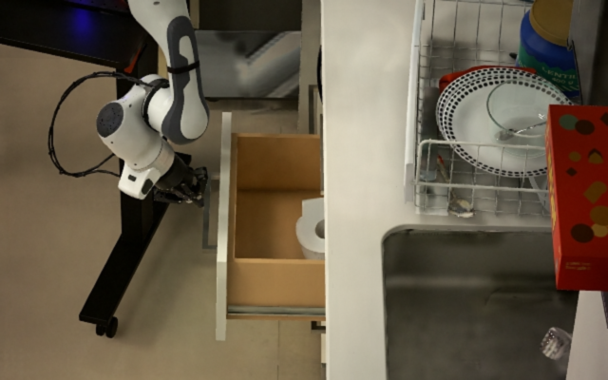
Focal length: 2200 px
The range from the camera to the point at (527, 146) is 392 cm.
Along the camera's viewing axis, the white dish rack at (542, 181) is 412 cm out.
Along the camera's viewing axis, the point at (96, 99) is 564 cm out.
